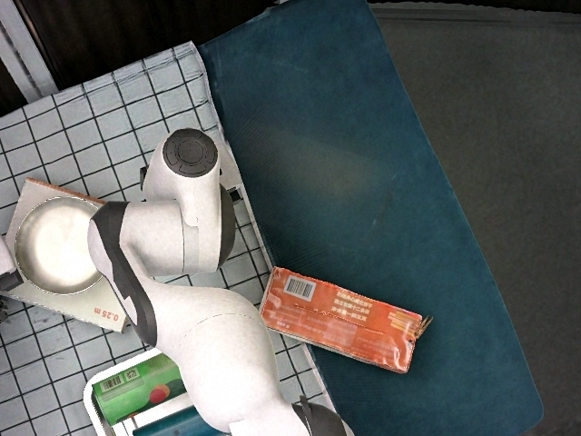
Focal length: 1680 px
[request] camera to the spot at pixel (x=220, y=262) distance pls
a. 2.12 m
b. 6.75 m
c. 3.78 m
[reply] a. 2.12 m
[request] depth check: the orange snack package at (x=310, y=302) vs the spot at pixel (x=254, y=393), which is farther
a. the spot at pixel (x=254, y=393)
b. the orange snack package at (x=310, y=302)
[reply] b. the orange snack package at (x=310, y=302)
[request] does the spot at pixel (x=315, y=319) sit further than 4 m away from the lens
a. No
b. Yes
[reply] a. No
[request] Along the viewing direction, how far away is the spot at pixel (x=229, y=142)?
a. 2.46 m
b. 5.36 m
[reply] a. 2.46 m
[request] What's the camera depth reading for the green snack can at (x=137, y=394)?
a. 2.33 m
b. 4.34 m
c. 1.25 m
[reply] a. 2.33 m
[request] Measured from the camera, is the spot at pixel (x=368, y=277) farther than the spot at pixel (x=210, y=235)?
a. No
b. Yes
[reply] b. Yes
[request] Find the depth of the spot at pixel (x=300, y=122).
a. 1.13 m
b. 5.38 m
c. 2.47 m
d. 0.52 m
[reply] c. 2.47 m
